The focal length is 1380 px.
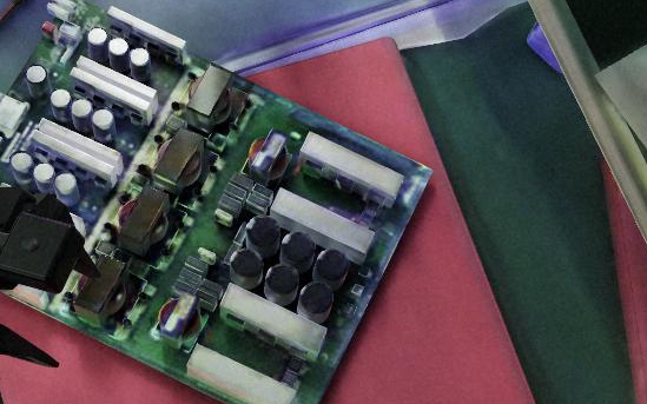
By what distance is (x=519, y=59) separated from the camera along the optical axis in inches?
49.81

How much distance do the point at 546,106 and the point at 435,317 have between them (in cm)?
23.9

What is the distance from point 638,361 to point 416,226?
0.723ft

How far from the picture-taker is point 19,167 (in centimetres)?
111.2

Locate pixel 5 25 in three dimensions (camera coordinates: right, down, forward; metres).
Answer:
(-0.276, -0.154, 1.235)

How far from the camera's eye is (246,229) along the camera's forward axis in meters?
1.111

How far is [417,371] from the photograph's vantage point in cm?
112.6

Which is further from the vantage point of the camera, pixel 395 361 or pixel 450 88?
pixel 450 88

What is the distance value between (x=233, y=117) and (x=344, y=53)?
0.123m

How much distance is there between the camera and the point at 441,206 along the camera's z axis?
1.181m

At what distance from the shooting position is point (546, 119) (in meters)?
1.245

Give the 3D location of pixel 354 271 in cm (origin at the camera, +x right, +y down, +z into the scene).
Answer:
(2.5, 5.7, 113.8)

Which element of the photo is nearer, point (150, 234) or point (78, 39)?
point (150, 234)

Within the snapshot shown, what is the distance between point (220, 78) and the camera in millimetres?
1146

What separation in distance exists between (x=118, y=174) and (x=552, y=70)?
408 mm

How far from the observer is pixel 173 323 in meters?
1.075

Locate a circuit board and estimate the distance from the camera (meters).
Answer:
(230, 266), 1.110 meters
